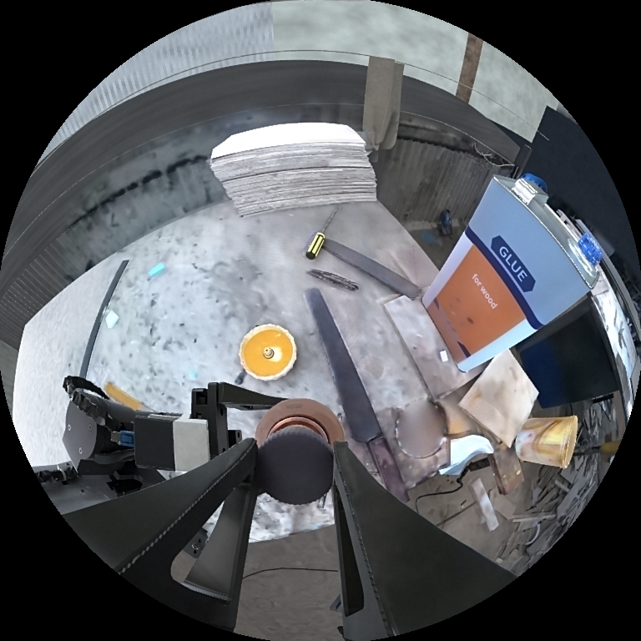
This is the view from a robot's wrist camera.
* **the hand saw @ <338, 352> depth (from camera) (centimeters):** 39.1
* **the flat grey bar @ <387, 274> or the dark bottle cap @ <297, 472> in front:** dark bottle cap
* **the beige square sheet @ <492, 396> vs point <229, 163> farther:** point <229, 163>
* **the board @ <430, 368> or point <251, 134> in front:** board @ <430, 368>
* **the yellow cylindrical container @ <531, 441> to the flat grey bar @ <387, 274> dist (centimeters):** 45.4
* **the large glue tin @ <488, 310> camera range (centimeters):** 25.9
* **the hand saw @ <338, 352> to the large glue tin @ <488, 310> straight line (centimeters):** 25.9
* **point <388, 465> vs point <477, 219> closest:** point <477, 219>
